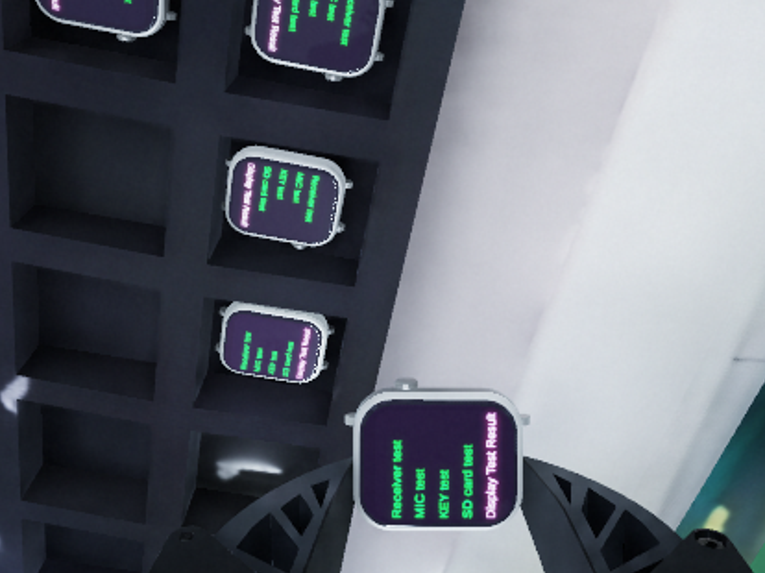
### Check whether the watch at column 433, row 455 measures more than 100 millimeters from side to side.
no

